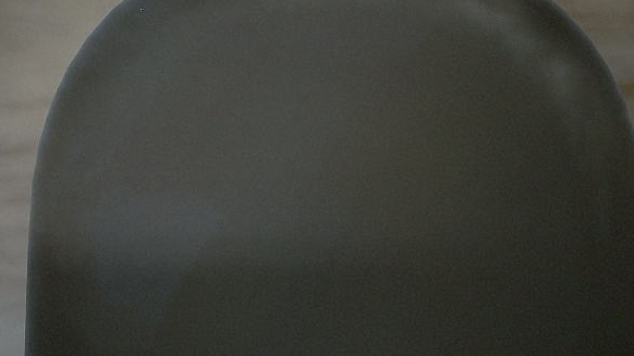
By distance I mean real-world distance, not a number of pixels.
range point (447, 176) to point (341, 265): 1.2cm.
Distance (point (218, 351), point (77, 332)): 1.3cm.
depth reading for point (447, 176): 5.3cm.
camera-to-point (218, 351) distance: 5.3cm.
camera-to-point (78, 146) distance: 5.5cm.
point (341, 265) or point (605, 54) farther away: Point (605, 54).
